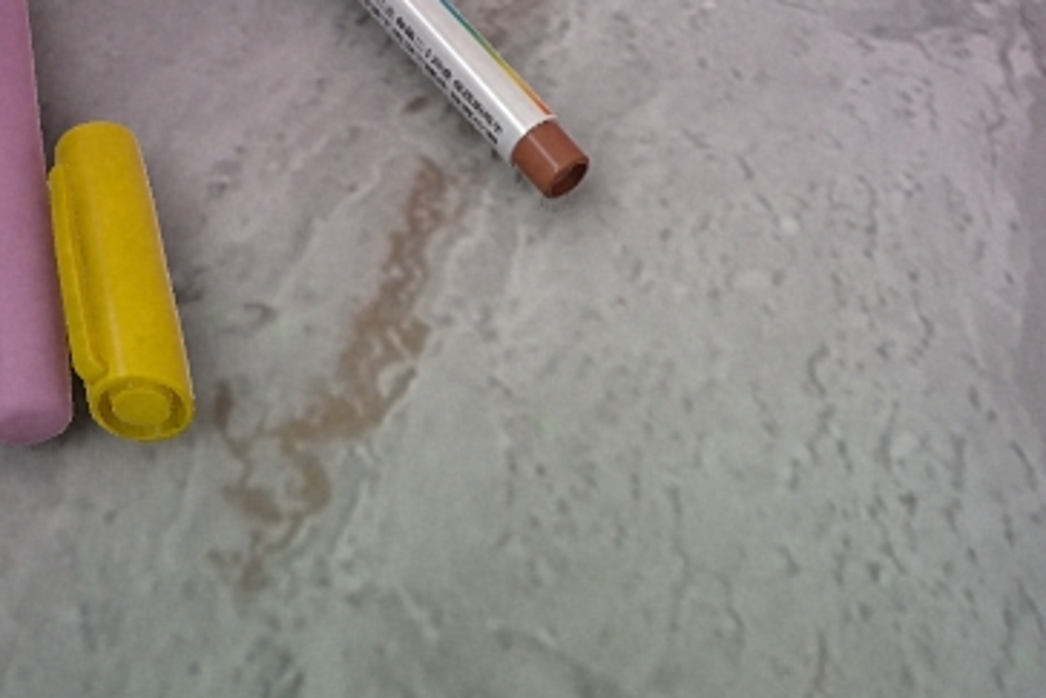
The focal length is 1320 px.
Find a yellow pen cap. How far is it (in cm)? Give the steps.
Position in the image: (116, 262)
Edges: (63, 294), (169, 272)
Span in pixels = √((169 - 63)² + (294 - 272)²) = 108 px
Real span ≈ 1.3 cm
Depth = focal length · real span / span in pixels = 1320 · 1.3 / 108 = 15.9 cm
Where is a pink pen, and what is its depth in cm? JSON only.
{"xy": [30, 346], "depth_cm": 15.1}
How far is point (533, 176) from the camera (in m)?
0.188
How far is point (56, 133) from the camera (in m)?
0.184
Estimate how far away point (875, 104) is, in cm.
22.0
